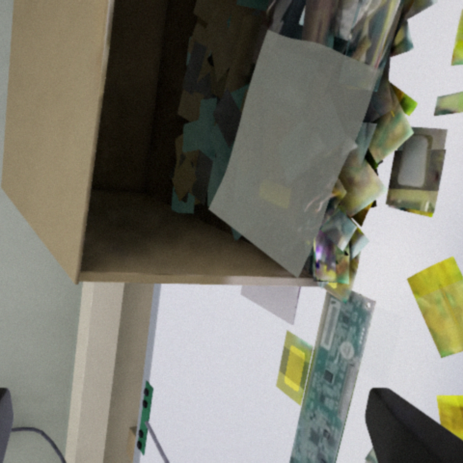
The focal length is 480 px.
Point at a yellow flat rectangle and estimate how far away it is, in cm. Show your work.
Location: (291, 379)
Edge pixels: (288, 396), (300, 338)
Size in the image = √((300 − 288)² + (396 − 338)²) = 59 px
Physical size ≈ 4.1 cm
Depth = focal length × physical size / size in the image = 480 × 4.1 / 59 = 33.4 cm
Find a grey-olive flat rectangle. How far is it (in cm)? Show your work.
Location: (415, 195)
Edge pixels: (409, 212), (424, 127)
Size in the image = √((424 − 409)² + (212 − 127)²) = 86 px
Physical size ≈ 4.3 cm
Depth = focal length × physical size / size in the image = 480 × 4.3 / 86 = 24.0 cm
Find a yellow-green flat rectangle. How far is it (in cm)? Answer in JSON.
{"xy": [445, 302], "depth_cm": 23.0}
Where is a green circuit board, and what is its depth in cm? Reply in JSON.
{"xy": [336, 361], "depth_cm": 29.0}
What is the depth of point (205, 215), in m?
0.425
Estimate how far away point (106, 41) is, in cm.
21.0
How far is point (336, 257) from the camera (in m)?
0.275
